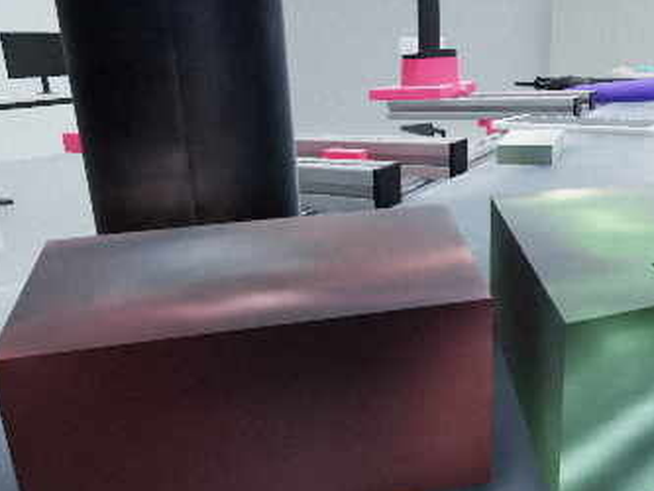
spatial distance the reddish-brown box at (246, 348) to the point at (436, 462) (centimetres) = 4.7
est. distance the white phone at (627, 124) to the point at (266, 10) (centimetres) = 52.9
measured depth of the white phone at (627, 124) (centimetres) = 60.4
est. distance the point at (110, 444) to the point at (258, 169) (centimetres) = 10.9
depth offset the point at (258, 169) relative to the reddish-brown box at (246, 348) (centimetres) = 9.1
